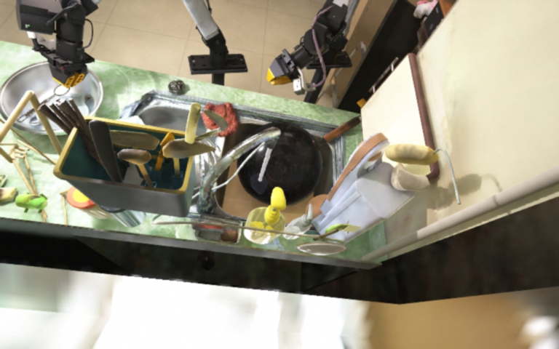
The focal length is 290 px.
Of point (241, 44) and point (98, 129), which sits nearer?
point (98, 129)

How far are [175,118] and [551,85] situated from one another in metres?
0.997

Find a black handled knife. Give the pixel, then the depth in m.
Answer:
[102,134], 0.375 m

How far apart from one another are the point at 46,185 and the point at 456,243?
155.0 cm

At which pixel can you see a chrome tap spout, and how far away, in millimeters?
(271, 136), 714 millimeters

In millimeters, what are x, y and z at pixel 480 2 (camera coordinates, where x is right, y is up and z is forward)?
(407, 348, 581)

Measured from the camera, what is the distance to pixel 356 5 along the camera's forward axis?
0.972m

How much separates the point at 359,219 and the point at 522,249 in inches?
30.36

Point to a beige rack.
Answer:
(33, 101)

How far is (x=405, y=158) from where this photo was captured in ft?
1.675

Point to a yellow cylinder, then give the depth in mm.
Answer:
(422, 158), 495 mm

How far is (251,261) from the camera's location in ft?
4.931

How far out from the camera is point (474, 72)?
1.864 ft

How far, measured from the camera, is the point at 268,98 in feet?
3.528

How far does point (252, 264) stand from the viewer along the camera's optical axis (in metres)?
1.498

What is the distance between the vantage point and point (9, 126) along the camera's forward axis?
393mm

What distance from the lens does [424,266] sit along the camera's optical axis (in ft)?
4.857

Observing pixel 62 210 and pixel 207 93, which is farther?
pixel 207 93

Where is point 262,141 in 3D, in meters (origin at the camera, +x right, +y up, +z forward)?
(-0.042, 0.081, 0.699)

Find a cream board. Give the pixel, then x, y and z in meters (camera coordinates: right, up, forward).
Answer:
[403,109], at (0.328, 0.172, 0.760)

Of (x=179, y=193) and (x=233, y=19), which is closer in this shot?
(x=179, y=193)

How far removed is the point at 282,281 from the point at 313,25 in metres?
1.198
